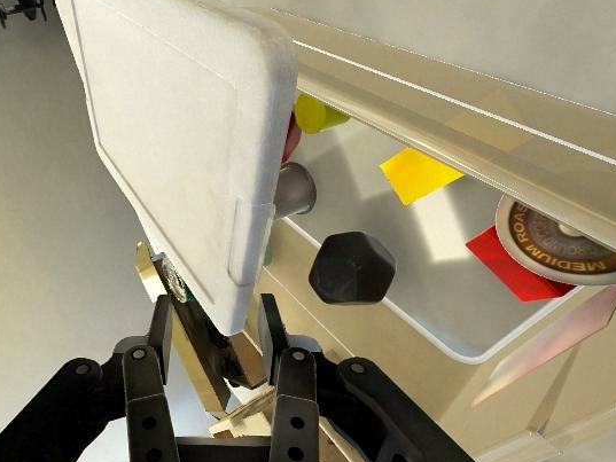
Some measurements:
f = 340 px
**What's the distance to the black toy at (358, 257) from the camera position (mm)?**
258

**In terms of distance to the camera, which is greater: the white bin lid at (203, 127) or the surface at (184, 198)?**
surface at (184, 198)

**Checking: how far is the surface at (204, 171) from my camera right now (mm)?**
198

